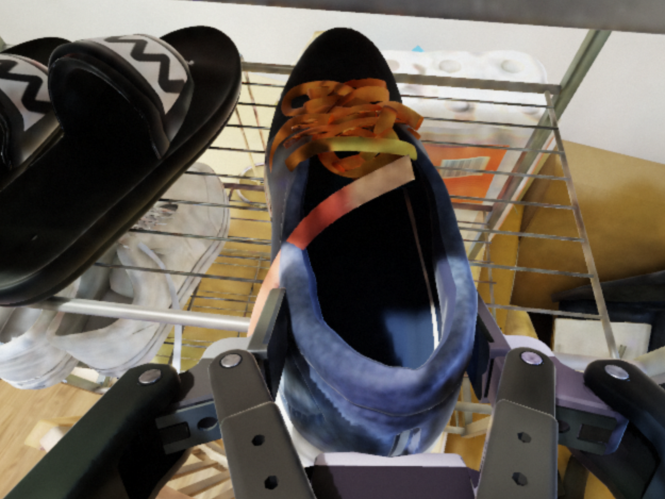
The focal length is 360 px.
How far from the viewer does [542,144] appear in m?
0.405

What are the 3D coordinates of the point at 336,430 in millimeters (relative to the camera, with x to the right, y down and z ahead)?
(2, 59, 114)

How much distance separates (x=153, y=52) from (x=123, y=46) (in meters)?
0.024

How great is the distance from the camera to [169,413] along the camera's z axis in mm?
87

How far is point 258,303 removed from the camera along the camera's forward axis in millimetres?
147

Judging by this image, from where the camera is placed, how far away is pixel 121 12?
3.683 feet

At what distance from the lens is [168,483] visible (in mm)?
1183

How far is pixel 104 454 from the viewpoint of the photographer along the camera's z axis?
0.071 m

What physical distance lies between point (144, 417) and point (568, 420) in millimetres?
101

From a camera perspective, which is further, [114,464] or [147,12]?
[147,12]

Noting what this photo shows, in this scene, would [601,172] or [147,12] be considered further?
[147,12]

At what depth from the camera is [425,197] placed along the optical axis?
0.202m

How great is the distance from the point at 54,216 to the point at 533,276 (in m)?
0.937

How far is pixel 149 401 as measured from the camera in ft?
0.271

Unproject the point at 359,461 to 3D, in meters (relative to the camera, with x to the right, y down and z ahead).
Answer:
(0.006, 0.043, 0.071)

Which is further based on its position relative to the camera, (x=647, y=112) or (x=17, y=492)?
(x=647, y=112)

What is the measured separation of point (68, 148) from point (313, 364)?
0.956ft
